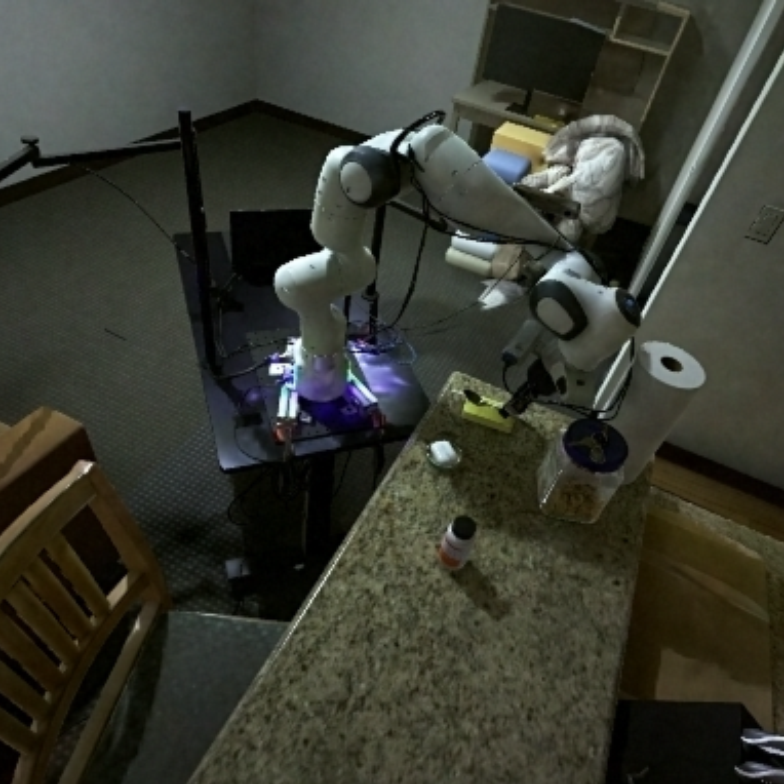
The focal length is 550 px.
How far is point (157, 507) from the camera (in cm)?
205.9
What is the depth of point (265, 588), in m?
1.90
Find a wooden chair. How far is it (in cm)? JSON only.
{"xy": [113, 766], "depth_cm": 97.2}
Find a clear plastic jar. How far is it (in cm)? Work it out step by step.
Position in the image: (569, 489)
Opposite edges: (543, 462), (607, 503)
Size in pixels = sqrt((607 - 543)^2 + (503 - 462)^2) = 76 px
Physical size ≈ 14.0 cm
Depth = focal length * physical size / size in pixels = 550 * 14.0 / 76 = 101.3 cm
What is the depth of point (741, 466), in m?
2.51
